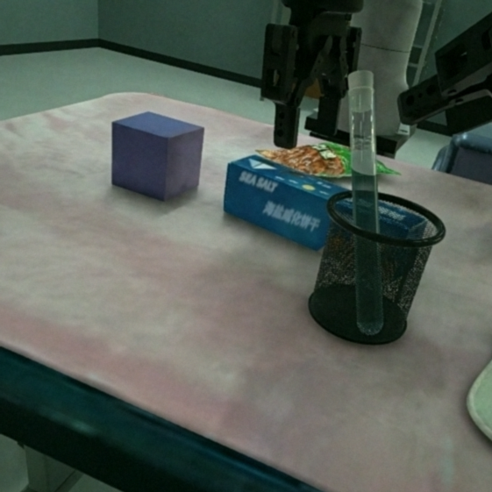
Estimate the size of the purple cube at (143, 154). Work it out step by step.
Physical size ≈ 9.9 cm
Opposite edges: (111, 151), (200, 161)
Apparent size = sqrt((200 - 111)^2 + (161 - 151)^2) = 90 px
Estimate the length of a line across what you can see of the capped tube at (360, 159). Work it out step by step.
Physical size ≈ 2.0 cm
Opposite edges: (350, 160), (376, 159)
Apparent size = sqrt((376 - 350)^2 + (160 - 159)^2) = 26 px
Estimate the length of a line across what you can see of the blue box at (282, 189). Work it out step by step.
Physical size ≈ 7.2 cm
Opposite edges: (266, 229), (292, 168)
Apparent size = sqrt((292 - 266)^2 + (229 - 168)^2) = 66 px
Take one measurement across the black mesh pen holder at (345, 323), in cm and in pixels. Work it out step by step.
Physical size ≈ 12.5 cm
Opposite edges: (362, 344), (390, 194)
Apparent size = sqrt((390 - 362)^2 + (344 - 194)^2) = 153 px
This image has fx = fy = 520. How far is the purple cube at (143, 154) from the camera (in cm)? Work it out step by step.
Depth = focal length * physical size / apparent size = 520 * 9.9 / 90 = 57.2 cm
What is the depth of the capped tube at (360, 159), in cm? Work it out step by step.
Depth = focal length * physical size / apparent size = 520 * 2.0 / 26 = 40.0 cm
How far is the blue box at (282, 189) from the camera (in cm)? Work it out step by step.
Depth = focal length * physical size / apparent size = 520 * 7.2 / 66 = 56.7 cm
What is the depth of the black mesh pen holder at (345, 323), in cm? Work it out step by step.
Depth = focal length * physical size / apparent size = 520 * 12.5 / 153 = 42.5 cm
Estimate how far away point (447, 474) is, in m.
0.31
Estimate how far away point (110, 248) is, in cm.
46.5
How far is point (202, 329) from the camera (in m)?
0.39
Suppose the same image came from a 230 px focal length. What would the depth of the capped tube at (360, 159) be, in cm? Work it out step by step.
Depth = focal length * physical size / apparent size = 230 * 2.0 / 26 = 17.7 cm
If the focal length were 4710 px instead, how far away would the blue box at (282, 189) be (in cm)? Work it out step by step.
Depth = focal length * physical size / apparent size = 4710 * 7.2 / 66 = 513.8 cm
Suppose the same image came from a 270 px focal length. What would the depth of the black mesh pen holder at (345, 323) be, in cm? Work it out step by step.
Depth = focal length * physical size / apparent size = 270 * 12.5 / 153 = 22.1 cm
